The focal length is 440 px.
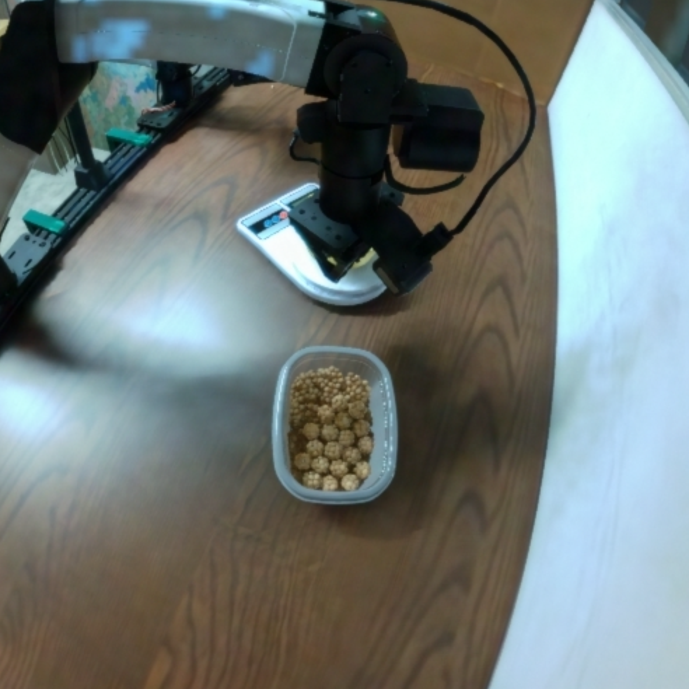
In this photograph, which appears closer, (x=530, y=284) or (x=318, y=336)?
(x=318, y=336)

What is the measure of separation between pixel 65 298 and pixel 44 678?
1.610ft

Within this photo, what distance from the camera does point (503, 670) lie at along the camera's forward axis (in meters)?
0.376

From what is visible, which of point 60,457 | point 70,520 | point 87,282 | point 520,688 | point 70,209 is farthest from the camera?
point 70,209

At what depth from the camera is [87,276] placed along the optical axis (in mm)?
549

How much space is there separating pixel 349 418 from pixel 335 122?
0.966 feet

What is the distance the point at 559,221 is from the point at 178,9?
2.419ft

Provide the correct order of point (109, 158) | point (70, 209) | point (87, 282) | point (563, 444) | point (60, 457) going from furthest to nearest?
point (109, 158) > point (70, 209) > point (87, 282) > point (563, 444) > point (60, 457)

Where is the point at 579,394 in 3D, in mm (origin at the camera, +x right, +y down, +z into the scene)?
(291, 65, 496)

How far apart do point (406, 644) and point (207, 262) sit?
0.543 meters

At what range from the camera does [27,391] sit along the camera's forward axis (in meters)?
0.457

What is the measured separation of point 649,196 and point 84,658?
2.721ft

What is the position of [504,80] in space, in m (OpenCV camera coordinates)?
(0.440, -0.694, 0.980)

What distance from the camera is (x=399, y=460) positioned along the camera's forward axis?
49.8cm

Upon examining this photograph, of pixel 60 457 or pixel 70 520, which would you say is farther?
pixel 60 457

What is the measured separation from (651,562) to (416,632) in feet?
0.836

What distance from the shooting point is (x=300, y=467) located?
43.8 cm

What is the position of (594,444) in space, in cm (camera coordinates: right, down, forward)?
(27.1, 11.2, 42.1)

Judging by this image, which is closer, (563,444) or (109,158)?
(563,444)

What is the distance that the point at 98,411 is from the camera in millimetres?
466

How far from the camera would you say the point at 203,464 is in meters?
0.461

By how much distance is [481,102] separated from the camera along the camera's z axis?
0.934m

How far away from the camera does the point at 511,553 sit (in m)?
0.458
